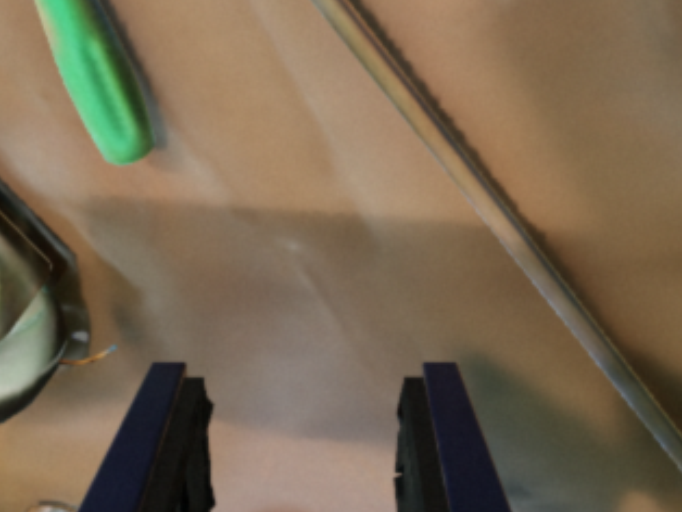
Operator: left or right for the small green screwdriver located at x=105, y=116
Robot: left
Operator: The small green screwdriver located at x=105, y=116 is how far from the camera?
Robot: 12.6 centimetres
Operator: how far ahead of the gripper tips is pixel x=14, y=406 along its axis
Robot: 6.0 centimetres
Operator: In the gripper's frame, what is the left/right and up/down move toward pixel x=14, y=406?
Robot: left 5.6 centimetres and down 2.9 centimetres
